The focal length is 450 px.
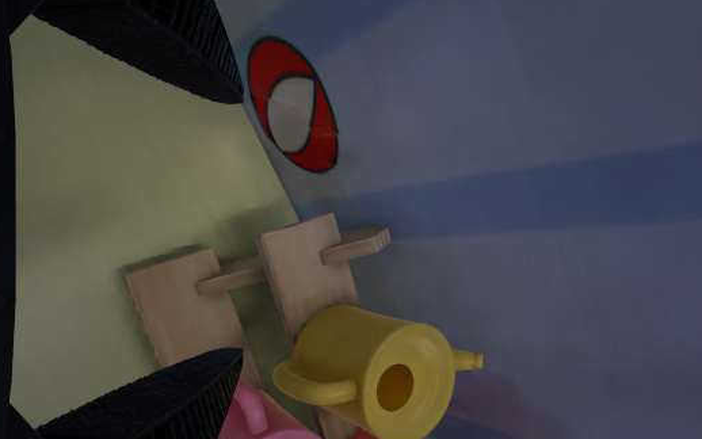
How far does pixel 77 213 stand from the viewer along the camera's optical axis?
484 mm

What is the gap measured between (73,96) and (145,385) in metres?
0.42

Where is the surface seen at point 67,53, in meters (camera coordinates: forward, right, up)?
(0.485, -0.250, 0.151)

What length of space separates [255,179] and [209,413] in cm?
43.5

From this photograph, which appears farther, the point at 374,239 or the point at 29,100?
the point at 29,100

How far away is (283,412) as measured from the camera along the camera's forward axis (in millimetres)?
450

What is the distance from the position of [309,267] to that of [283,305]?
1.65 inches

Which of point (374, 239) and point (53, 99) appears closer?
point (374, 239)

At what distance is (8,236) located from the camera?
0.08 metres

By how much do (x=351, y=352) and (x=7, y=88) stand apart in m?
0.32

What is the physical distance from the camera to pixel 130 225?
504 mm

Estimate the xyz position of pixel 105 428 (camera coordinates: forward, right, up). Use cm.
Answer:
(12.3, -5.7, -5.2)

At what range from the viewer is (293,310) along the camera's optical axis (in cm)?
43.8

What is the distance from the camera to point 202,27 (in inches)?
5.87

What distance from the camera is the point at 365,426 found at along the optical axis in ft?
1.13

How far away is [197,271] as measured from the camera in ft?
1.60
